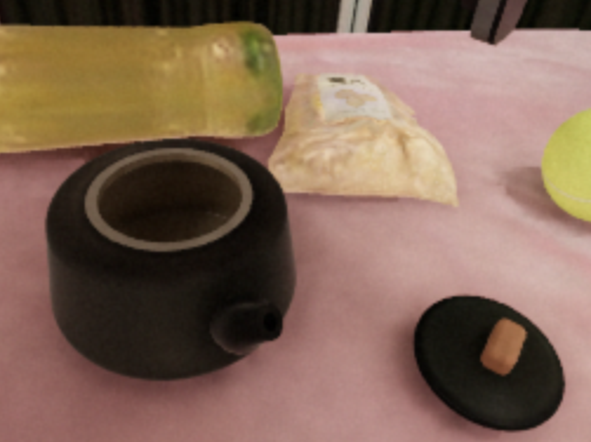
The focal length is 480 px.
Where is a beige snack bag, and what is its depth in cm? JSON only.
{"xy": [347, 153], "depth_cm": 26.8}
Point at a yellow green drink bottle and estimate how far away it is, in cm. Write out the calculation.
Pixel: (128, 78)
Edge pixels: (74, 26), (75, 145)
Size in the image = sqrt((75 - 74)^2 + (145 - 26)^2) = 119 px
Real size ≈ 6.0 cm
Depth = focal length * real size / size in the image = 480 * 6.0 / 119 = 24.2 cm
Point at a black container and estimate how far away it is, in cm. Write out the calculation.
Pixel: (213, 271)
Edge pixels: (47, 268), (294, 250)
Size in the image = sqrt((294 - 47)^2 + (268 - 250)^2) = 248 px
Real size ≈ 8.3 cm
Depth = focal length * real size / size in the image = 480 * 8.3 / 248 = 16.1 cm
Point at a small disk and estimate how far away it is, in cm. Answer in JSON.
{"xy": [479, 351], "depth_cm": 18.8}
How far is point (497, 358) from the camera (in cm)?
17.7
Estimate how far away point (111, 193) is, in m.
0.209
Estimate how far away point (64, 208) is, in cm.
16.7
